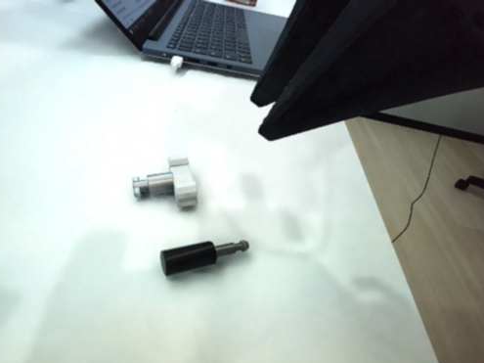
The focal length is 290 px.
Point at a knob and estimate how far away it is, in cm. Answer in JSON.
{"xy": [189, 194], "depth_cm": 16.8}
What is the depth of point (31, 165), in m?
0.18
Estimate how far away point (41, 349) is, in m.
0.11
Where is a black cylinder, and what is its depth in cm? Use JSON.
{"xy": [198, 255], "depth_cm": 14.1}
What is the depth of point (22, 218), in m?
0.15
